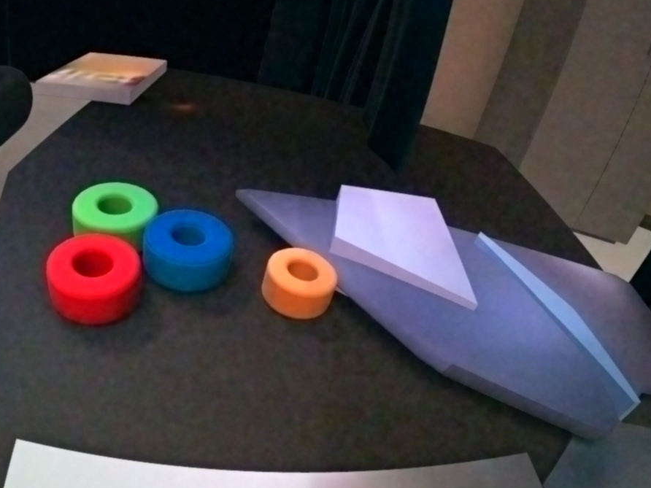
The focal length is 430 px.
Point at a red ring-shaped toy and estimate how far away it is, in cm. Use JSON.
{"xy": [82, 295], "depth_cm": 12.9}
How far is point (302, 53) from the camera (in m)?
0.428
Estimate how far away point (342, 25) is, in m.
0.730
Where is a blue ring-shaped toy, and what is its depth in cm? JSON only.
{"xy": [203, 259], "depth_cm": 15.7}
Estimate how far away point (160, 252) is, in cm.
15.4
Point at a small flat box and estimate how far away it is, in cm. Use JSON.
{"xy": [109, 68], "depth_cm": 33.7}
